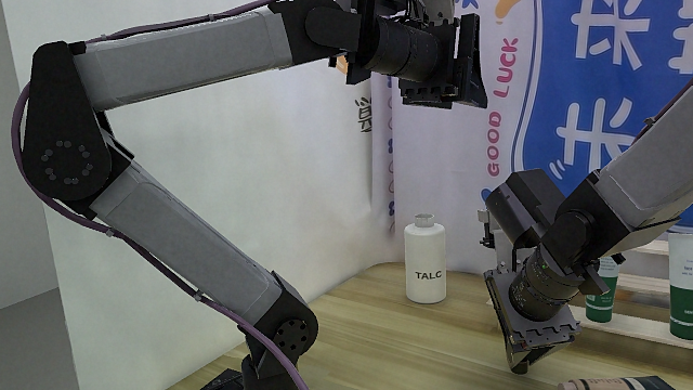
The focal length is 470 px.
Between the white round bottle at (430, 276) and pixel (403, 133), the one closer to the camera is the white round bottle at (430, 276).
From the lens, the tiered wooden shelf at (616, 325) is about 0.614 m away.
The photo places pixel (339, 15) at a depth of 0.447 m.
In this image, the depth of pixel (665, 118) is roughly 0.343 m.
